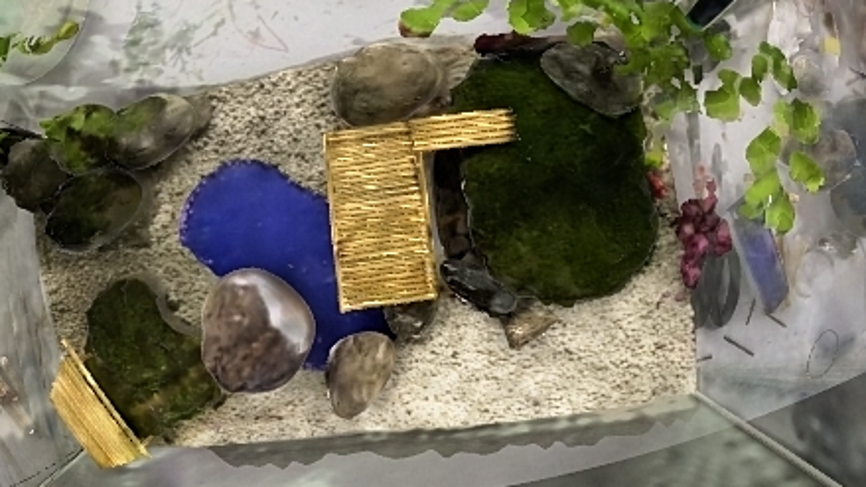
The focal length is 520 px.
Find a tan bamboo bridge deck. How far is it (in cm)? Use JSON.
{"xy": [379, 208], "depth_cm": 28.3}
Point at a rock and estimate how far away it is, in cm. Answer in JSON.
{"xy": [257, 320], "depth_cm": 28.4}
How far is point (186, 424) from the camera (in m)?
0.316
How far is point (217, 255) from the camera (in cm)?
33.4
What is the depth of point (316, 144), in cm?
31.6
